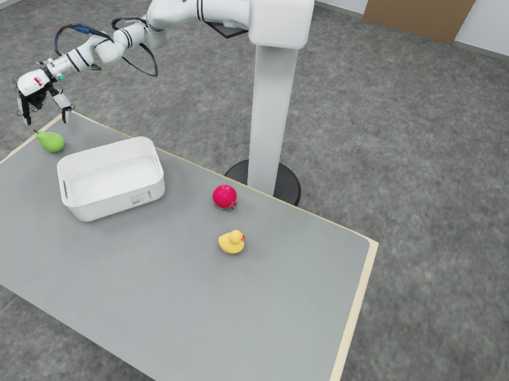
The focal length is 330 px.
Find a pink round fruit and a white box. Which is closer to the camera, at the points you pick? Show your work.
Pink round fruit: at (225, 194), depth ≈ 97.7 cm
White box: at (95, 173), depth ≈ 109.2 cm
Comparison: 97.7 < 109.2
Closer to the camera: pink round fruit
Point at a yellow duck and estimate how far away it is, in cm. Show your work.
Location: (232, 245)
Edges: (220, 247), (245, 237)
Size in the image = √((245 - 220)² + (247 - 237)²) = 27 px
Physical size ≈ 7.4 cm
Depth = focal length · physical size / size in the image = 330 · 7.4 / 27 = 90.4 cm
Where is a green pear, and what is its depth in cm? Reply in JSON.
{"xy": [46, 141], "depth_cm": 108.8}
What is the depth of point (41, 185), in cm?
105.8
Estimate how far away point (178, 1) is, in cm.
91.5
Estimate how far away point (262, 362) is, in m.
0.781
